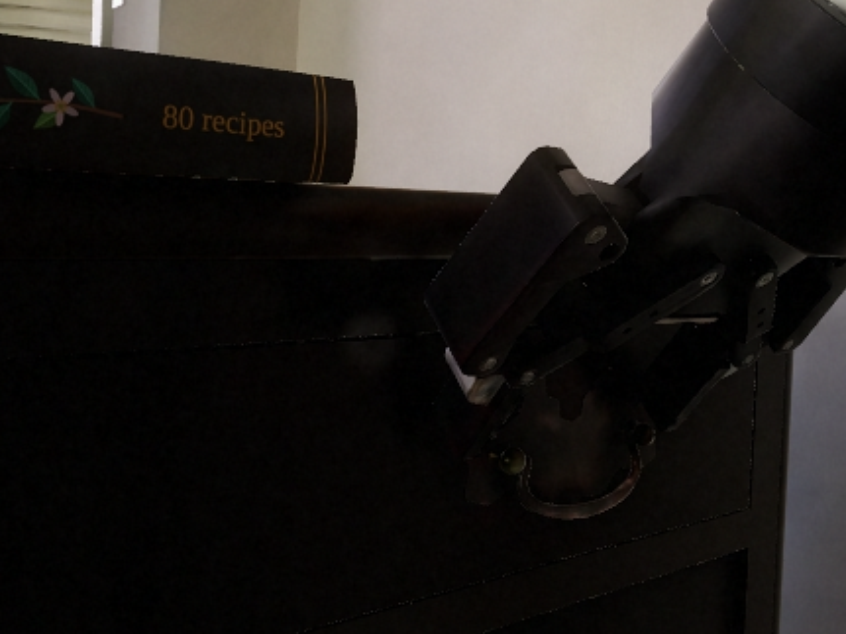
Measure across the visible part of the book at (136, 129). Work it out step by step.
True size ≈ 2.7 cm
Edges: (134, 174), (141, 51)
Size in pixels = √((141 − 134)² + (174 − 51)²) = 123 px
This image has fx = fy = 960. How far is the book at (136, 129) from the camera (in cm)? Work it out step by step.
Depth = focal length × true size / size in pixels = 960 × 2.7 / 123 = 21.1 cm
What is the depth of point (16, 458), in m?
0.228
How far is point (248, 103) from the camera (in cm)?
22.3
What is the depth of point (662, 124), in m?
0.253
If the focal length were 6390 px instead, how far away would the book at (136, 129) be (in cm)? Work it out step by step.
Depth = focal length × true size / size in pixels = 6390 × 2.7 / 123 = 140.3 cm
